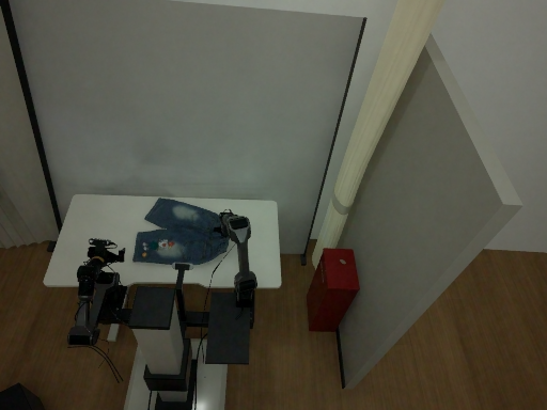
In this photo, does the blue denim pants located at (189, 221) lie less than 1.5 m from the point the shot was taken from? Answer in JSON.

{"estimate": false}

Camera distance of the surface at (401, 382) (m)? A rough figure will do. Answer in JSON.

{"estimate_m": 2.6}

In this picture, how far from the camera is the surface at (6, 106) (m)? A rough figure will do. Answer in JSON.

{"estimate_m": 2.0}

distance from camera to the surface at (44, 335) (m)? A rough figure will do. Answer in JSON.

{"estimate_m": 2.5}

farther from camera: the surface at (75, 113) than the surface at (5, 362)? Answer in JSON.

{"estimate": false}

